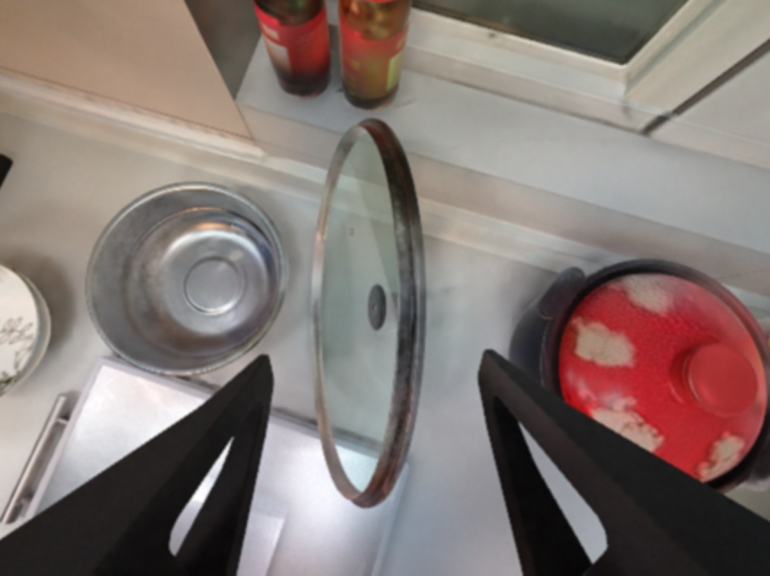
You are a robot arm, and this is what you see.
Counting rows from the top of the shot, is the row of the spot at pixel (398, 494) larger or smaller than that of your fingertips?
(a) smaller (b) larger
(b)
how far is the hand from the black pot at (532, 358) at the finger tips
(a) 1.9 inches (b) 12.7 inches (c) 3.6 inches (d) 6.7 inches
(b)
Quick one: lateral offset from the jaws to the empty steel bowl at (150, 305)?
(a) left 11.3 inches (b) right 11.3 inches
(a)
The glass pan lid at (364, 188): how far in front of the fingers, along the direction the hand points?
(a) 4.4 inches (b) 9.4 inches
(b)
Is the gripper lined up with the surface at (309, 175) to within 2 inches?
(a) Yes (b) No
(b)
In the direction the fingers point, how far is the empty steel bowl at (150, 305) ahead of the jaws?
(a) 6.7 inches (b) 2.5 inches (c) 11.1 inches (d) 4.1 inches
(c)
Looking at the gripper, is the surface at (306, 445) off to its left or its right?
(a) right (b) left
(b)
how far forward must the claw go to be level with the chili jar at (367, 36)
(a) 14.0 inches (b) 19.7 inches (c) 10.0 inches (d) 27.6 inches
(c)
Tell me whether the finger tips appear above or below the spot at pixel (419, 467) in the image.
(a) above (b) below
(a)
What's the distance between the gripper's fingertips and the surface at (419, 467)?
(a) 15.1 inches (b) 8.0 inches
(a)
